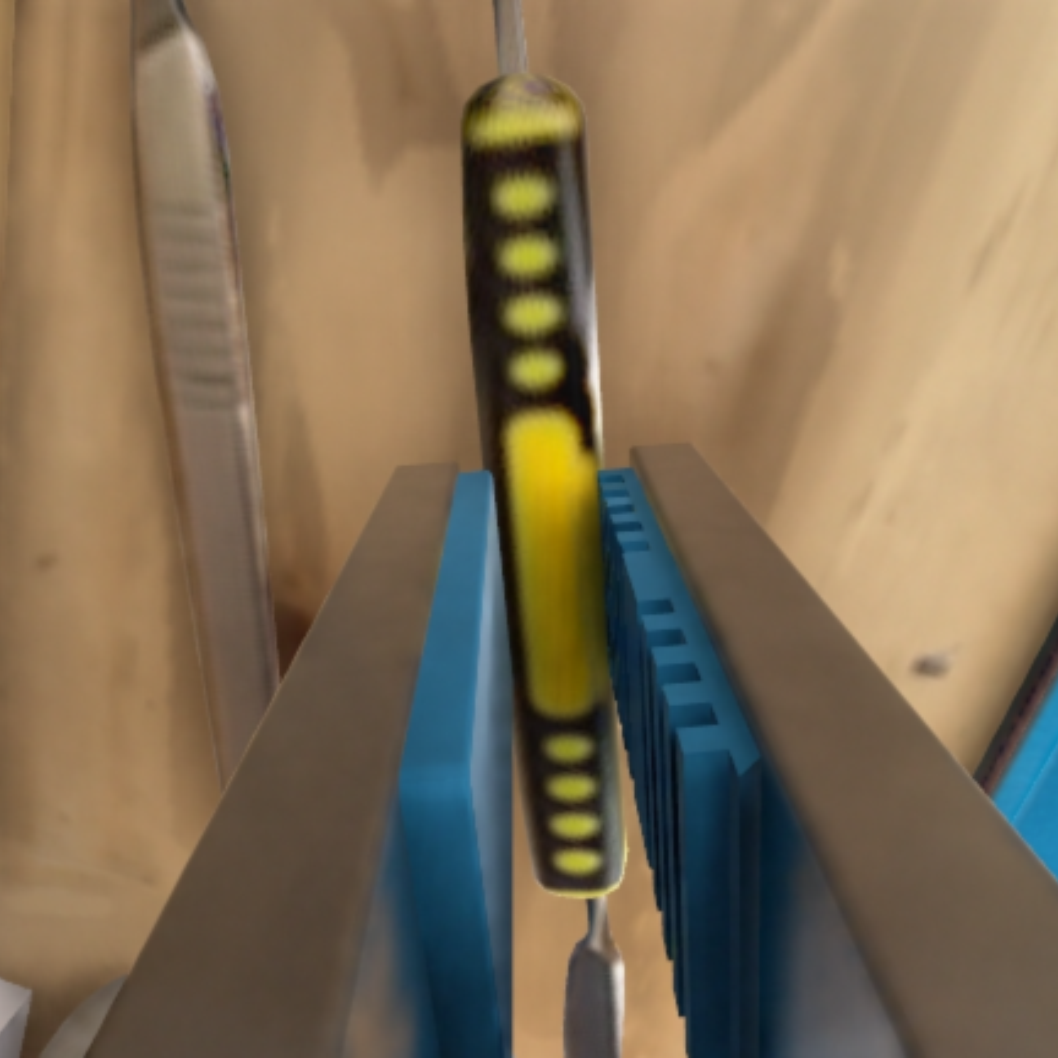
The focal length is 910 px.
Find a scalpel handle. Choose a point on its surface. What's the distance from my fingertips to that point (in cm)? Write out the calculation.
Where the fingertips would meet: pixel (553, 572), depth ≈ 8.6 cm
Scalpel handle: pixel (236, 586), depth ≈ 11.6 cm
Ahead = object depth - fingertip depth = 11.6 - 8.6 = 3.0 cm
Right of the fingertips ≈ -4.1 cm
Down from the fingertips ≈ 0.3 cm
Total distance = √(ahead² + right² + down²) = √(3.0² + (-4.1)² + 0.3²) = 5.1 cm
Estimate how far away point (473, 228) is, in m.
0.073
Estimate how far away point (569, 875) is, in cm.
9.5
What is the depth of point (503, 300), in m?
0.074
